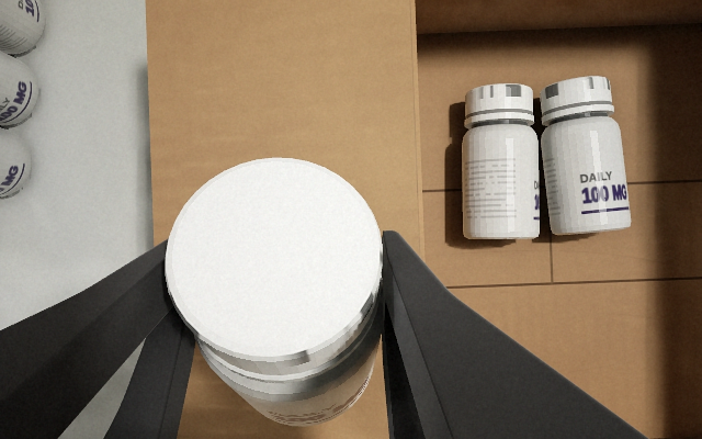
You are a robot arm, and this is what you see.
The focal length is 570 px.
[request] Distance of the spot at (493, 67) relative to the white jar at pixel (576, 181)? (Unit: inches)
[reply] 3.3 in
[request] Nearer to camera: the spot at (635, 385), or the spot at (171, 78)?
[reply] the spot at (171, 78)
[request] please estimate depth for the white jar at pixel (576, 181)
(Unit: inches)
[reply] 11.2 in
[request] What depth does the camera see the spot at (55, 218) at? (Unit: inches)
[reply] 12.8 in
